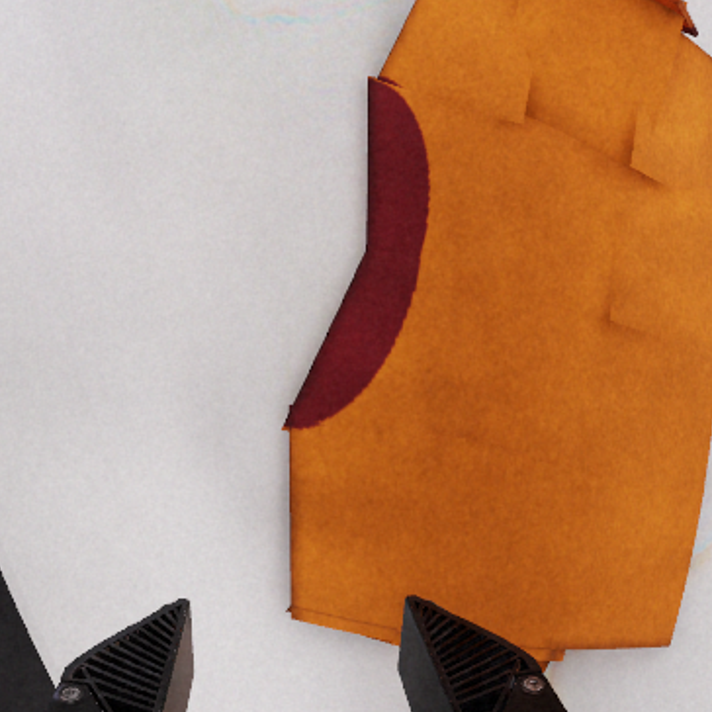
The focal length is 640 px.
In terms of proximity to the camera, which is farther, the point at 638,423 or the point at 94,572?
the point at 638,423

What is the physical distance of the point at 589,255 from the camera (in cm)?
27.1

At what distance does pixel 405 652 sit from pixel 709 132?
0.950ft

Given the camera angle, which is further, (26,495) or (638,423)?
(638,423)

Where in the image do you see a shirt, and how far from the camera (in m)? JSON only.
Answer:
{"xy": [433, 460], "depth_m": 0.255}

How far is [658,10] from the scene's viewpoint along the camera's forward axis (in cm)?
24.6

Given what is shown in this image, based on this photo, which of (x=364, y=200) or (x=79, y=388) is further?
(x=364, y=200)

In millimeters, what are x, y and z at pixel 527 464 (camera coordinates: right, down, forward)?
(72, 45, 259)

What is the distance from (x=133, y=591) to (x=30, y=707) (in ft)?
2.036

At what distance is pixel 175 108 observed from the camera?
0.897ft

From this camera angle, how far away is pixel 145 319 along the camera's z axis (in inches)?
10.29

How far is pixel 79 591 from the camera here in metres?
0.244

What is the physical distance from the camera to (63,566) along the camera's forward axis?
24.5 cm

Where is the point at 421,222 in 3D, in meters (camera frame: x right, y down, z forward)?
(0.029, -0.058, 0.273)

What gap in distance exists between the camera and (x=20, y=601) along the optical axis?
0.240m

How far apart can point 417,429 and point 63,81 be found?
233 mm

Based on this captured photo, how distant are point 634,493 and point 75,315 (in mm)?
259

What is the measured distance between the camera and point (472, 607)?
248 mm
